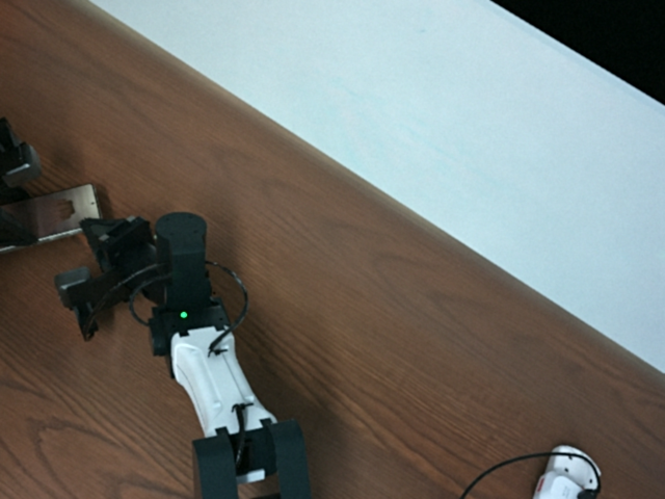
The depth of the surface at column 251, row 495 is 839mm.
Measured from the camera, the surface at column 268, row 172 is 1093mm away.
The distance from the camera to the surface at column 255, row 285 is 985mm.
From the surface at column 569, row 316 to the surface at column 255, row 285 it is 498mm.
